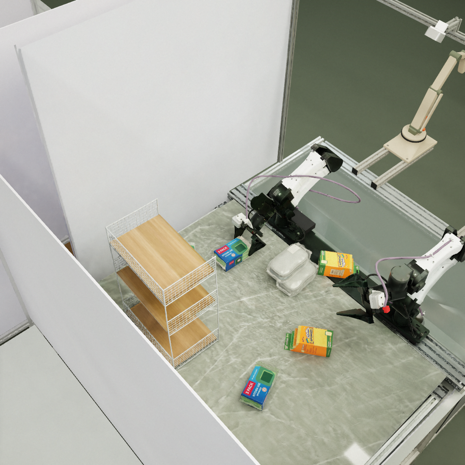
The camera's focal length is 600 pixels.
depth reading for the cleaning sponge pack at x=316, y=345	2.04 m
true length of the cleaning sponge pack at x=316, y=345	0.17 m
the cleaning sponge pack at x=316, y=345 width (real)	0.09 m
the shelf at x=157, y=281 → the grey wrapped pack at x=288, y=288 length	0.62 m
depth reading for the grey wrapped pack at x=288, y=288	2.20 m
